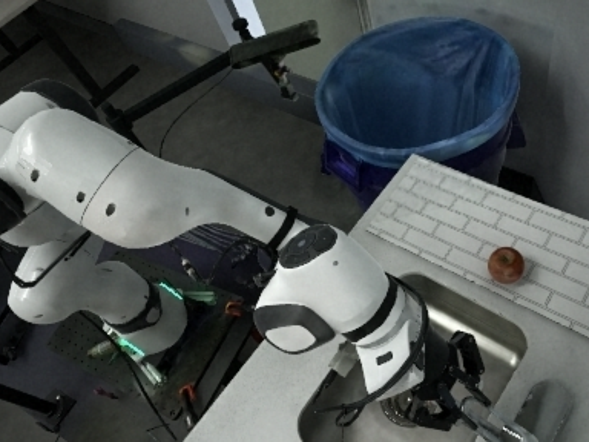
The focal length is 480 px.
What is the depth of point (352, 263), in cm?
50.8
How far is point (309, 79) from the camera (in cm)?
234.5
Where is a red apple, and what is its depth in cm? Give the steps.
Position in the image: (508, 263)
Opposite edges: (488, 265), (524, 265)
Span in pixels = 524 − 488 = 36 px
Actual span ≈ 6.1 cm
Depth = focal length × actual span / span in pixels = 480 × 6.1 / 36 = 81.3 cm
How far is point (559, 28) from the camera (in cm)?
131.0
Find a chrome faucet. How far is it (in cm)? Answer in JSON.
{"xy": [511, 430], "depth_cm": 66.2}
